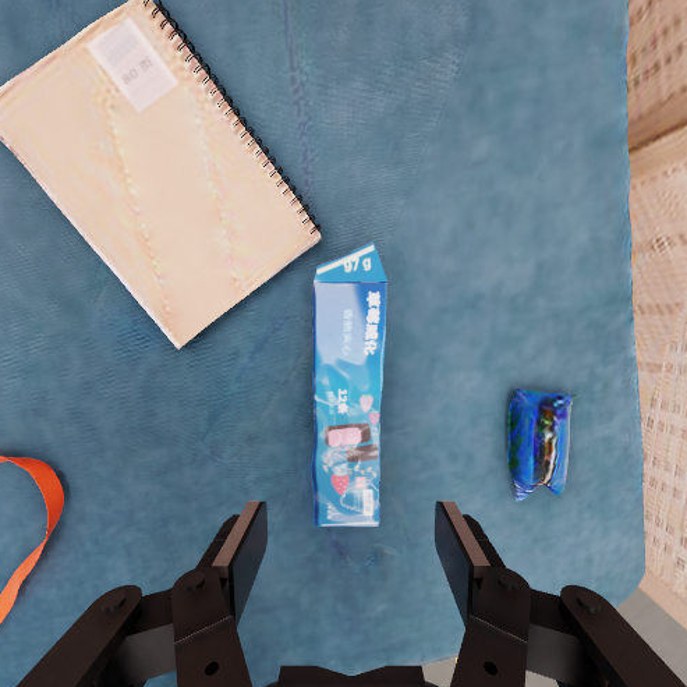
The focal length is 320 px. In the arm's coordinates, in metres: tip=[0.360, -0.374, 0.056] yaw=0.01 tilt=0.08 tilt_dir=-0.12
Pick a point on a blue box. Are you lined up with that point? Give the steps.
Blue box: at (340, 445)
Spot straight below the gripper: (339, 427)
Offset right in the picture ≈ 0.001 m
Offset up in the picture ≈ -0.015 m
Picture right, in the arm's axes = (cos(yaw), sin(yaw)) = (cos(0.01), sin(0.01)) = (1.000, 0.010)
Picture up, in the arm's axes = (-sin(yaw), cos(yaw)) = (-0.010, 1.000)
Move = offset right × picture right + offset up × picture up = 0.001 × (1.000, 0.010) + (-0.015) × (-0.010, 1.000) = (0.001, -0.015) m
Goal = tip + move = (0.360, -0.374) + (0.001, -0.015) = (0.361, -0.389) m
Distance to move = √(0.001² + (-0.015)²) = 0.015 m
Lined up (within 0.02 m)? 0.015 < 0.02, so yes
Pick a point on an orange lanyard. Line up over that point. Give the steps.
Orange lanyard: at (29, 464)
Spot straight below the gripper: (339, 427)
Offset right in the picture ≈ -0.256 m
Offset up in the picture ≈ -0.036 m
Picture right, in the arm's axes = (cos(yaw), sin(yaw)) = (cos(0.01), sin(0.01)) = (1.000, 0.010)
Picture up, in the arm's axes = (-sin(yaw), cos(yaw)) = (-0.010, 1.000)
Move = offset right × picture right + offset up × picture up = -0.256 × (1.000, 0.010) + (-0.036) × (-0.010, 1.000) = (-0.256, -0.039) m
Goal = tip + move = (0.360, -0.374) + (-0.256, -0.039) = (0.104, -0.413) m
Distance to move = √((-0.256)² + (-0.039)²) = 0.259 m
Lined up before the move (within 0.02 m)? 0.259 ≥ 0.02, so no
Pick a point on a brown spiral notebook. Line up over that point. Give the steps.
Brown spiral notebook: at (84, 124)
Spot straight below the gripper: (339, 427)
Offset right in the picture ≈ -0.186 m
Offset up in the picture ≈ 0.226 m
Picture right, in the arm's axes = (cos(yaw), sin(yaw)) = (cos(0.01), sin(0.01)) = (1.000, 0.010)
Picture up, in the arm's axes = (-sin(yaw), cos(yaw)) = (-0.010, 1.000)
Move = offset right × picture right + offset up × picture up = -0.186 × (1.000, 0.010) + 0.226 × (-0.010, 1.000) = (-0.188, 0.224) m
Goal = tip + move = (0.360, -0.374) + (-0.188, 0.224) = (0.172, -0.150) m
Distance to move = √((-0.188)² + 0.224²) = 0.292 m
Lined up before the move (within 0.02 m)? 0.292 ≥ 0.02, so no
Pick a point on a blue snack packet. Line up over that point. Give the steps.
Blue snack packet: at (548, 428)
Spot straight below the gripper: (339, 427)
Offset right in the picture ≈ 0.181 m
Offset up in the picture ≈ -0.011 m
Picture right, in the arm's axes = (cos(yaw), sin(yaw)) = (cos(0.01), sin(0.01)) = (1.000, 0.010)
Picture up, in the arm's axes = (-sin(yaw), cos(yaw)) = (-0.010, 1.000)
Move = offset right × picture right + offset up × picture up = 0.181 × (1.000, 0.010) + (-0.011) × (-0.010, 1.000) = (0.181, -0.009) m
Goal = tip + move = (0.360, -0.374) + (0.181, -0.009) = (0.541, -0.383) m
Distance to move = √(0.181² + (-0.009)²) = 0.181 m
Lined up before the move (within 0.02 m)? 0.181 ≥ 0.02, so no
